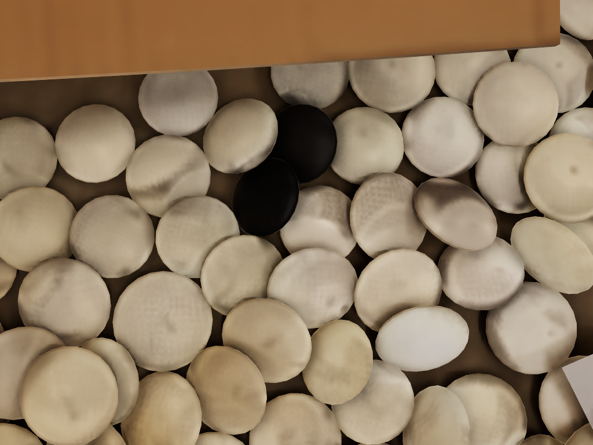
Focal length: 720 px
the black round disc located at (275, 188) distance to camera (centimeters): 34.9
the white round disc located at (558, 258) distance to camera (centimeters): 33.3
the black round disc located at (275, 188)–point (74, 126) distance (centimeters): 10.7
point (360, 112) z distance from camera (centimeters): 36.6
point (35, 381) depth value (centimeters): 32.4
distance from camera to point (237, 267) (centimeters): 34.5
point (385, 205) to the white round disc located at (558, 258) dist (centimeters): 8.3
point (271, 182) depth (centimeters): 35.0
